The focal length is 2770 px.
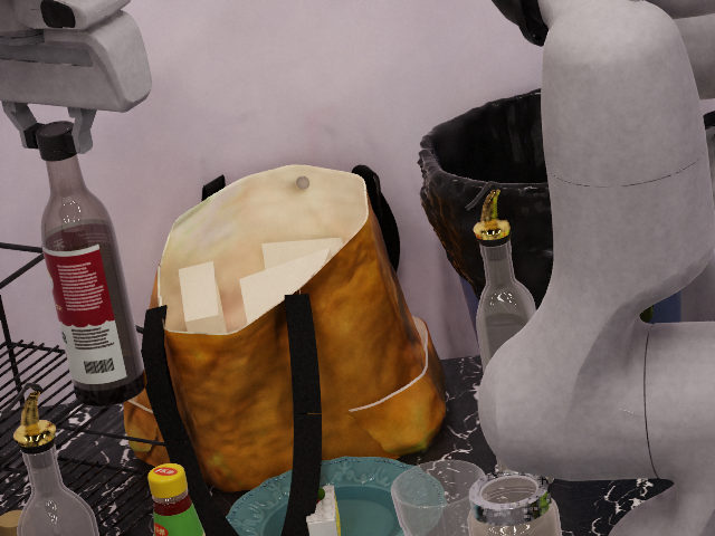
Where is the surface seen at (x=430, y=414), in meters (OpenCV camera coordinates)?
(0.071, 0.142, 2.684)

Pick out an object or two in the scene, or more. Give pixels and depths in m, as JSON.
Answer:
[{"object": "dark capped bottle", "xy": [98, 288], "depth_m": 2.347}, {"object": "clear glass bottle", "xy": [45, 477], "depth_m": 2.270}, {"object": "black wire dish rack", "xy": [18, 374], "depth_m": 2.638}]

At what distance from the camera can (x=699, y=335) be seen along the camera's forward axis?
1929 mm

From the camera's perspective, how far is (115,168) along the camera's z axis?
9.172ft

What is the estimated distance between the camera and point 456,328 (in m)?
2.86

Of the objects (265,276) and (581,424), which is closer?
(581,424)

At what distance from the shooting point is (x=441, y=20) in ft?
8.92

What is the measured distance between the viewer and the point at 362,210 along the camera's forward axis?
275.3 cm

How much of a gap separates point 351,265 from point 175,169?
0.890 ft

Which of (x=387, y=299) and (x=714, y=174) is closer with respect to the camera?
(x=714, y=174)

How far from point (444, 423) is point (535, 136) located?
0.975ft

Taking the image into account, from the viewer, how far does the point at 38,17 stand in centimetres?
222.2

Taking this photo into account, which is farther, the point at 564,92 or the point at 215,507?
the point at 215,507

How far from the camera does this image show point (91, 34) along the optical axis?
221.4cm

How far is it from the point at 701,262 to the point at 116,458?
101.9cm

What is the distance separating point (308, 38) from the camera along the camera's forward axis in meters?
2.73

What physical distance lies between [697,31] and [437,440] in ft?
2.01

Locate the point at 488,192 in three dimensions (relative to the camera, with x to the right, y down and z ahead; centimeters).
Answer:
(12.0, -6.9, 253.2)
